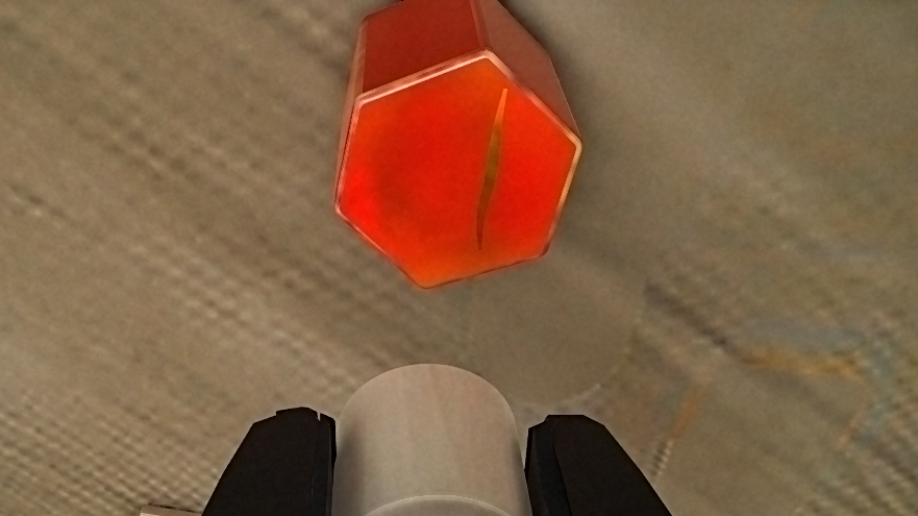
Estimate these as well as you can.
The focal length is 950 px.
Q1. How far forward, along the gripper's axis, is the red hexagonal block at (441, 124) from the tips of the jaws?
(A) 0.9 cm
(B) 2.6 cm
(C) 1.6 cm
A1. (B)

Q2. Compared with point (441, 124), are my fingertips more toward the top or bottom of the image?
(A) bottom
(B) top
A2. (A)

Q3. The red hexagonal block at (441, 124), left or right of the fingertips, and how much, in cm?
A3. Right: 0.2 cm

